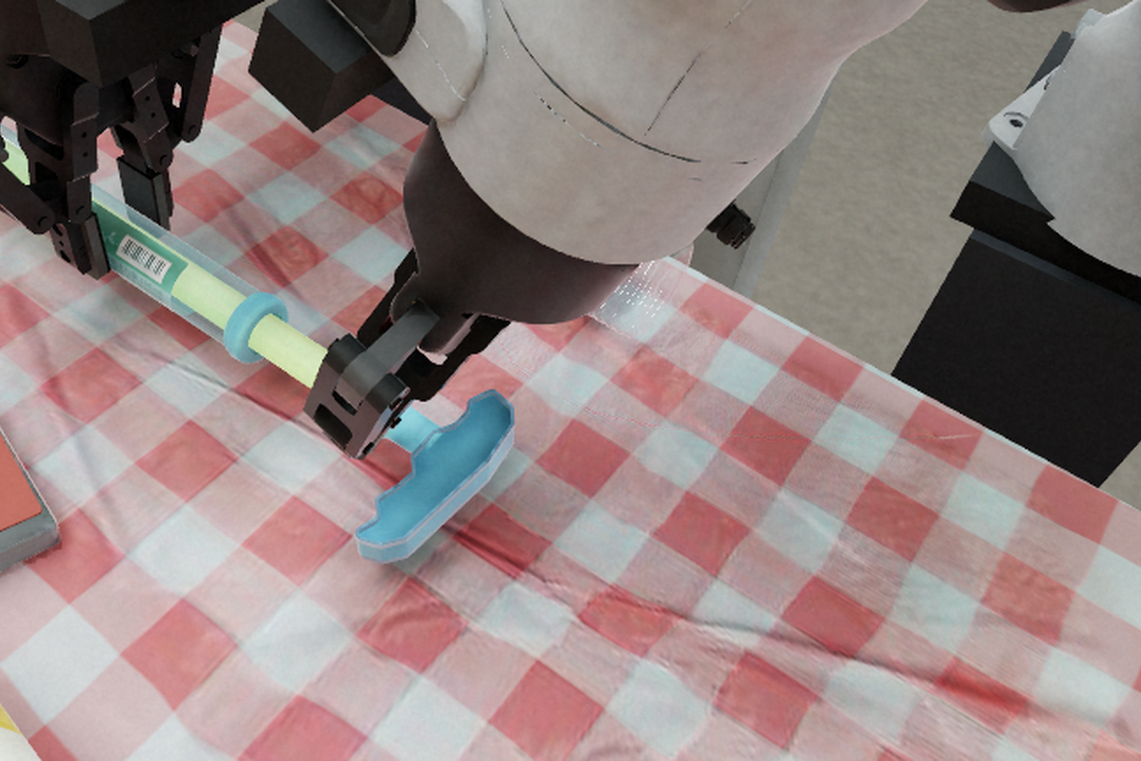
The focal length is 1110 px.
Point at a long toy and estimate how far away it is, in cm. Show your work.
Location: (182, 272)
Opposite edges: (182, 317), (215, 262)
Size in pixels = √((215 - 182)² + (317 - 262)²) = 64 px
True size ≈ 2.8 cm
Depth = focal length · true size / size in pixels = 1110 · 2.8 / 64 = 48.6 cm
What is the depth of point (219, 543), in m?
0.451
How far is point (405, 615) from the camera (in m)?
0.438
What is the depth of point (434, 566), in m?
0.454
